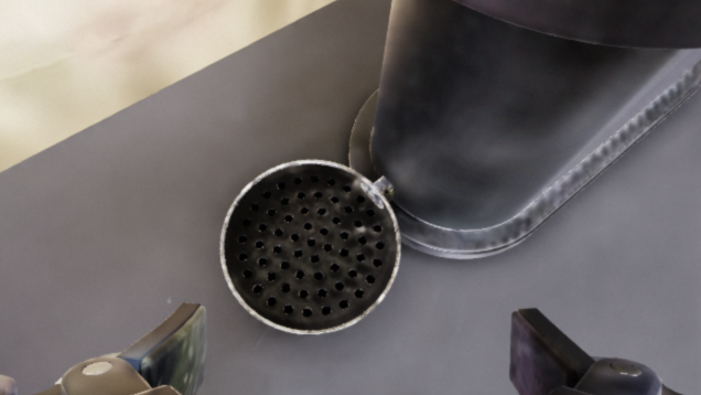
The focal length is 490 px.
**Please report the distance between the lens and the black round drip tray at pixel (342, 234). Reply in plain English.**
25.3 cm or so.

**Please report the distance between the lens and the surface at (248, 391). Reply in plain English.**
24.9 cm or so.

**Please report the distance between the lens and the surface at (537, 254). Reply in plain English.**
28.3 cm or so.

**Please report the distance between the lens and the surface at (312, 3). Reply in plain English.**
62.5 cm or so.

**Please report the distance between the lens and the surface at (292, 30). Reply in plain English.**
33.9 cm or so.

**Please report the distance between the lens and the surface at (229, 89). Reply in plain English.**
31.8 cm or so.

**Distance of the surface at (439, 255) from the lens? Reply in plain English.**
Looks like 27.6 cm.

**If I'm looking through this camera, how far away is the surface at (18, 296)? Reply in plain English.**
Close to 26.3 cm.

